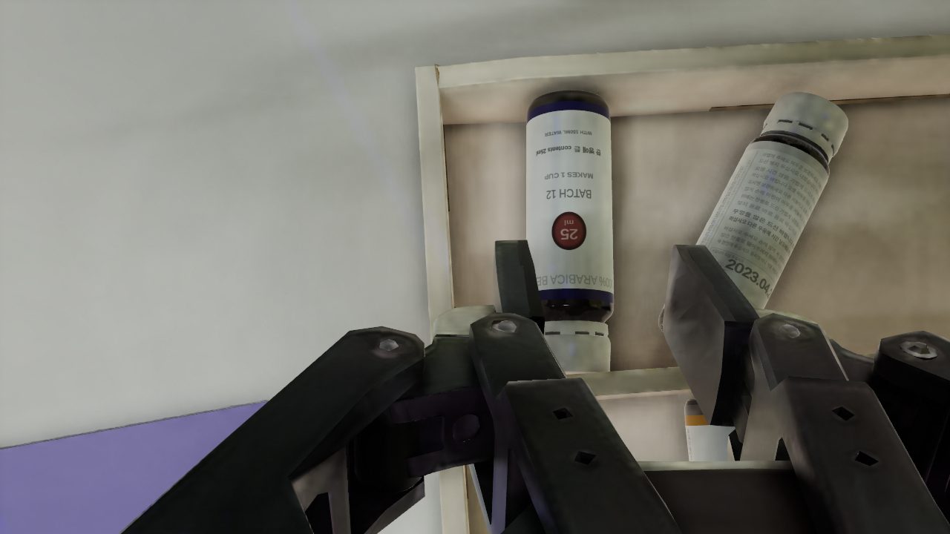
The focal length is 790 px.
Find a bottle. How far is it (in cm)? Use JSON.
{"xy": [585, 225], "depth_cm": 21.0}
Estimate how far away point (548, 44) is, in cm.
24.9
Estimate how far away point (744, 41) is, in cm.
25.2
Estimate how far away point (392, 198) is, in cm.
23.8
